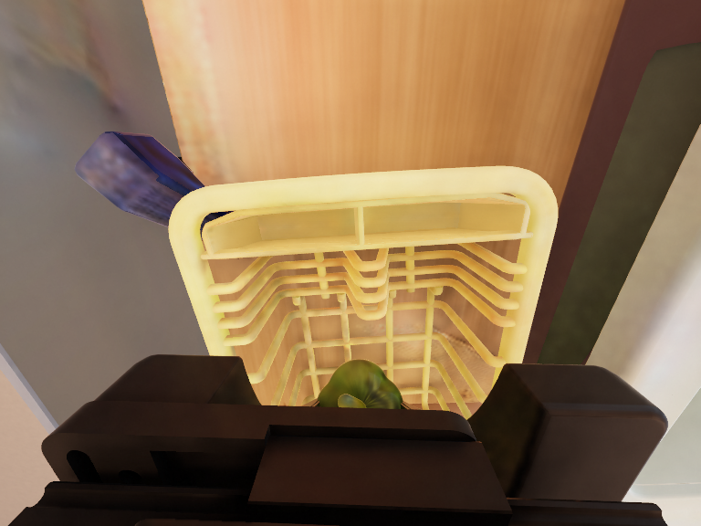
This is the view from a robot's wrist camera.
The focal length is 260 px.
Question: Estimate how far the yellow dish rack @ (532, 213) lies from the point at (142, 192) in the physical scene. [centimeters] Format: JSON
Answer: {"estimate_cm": 13.7}

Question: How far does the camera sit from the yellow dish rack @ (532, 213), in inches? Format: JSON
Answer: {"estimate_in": 3.4}

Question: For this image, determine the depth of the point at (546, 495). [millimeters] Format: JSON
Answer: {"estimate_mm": 46}

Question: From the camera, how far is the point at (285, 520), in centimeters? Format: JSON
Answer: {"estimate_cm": 2.9}

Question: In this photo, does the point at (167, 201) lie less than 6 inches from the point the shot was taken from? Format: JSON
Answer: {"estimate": true}

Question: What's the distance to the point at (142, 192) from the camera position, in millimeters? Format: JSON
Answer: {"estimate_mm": 93}

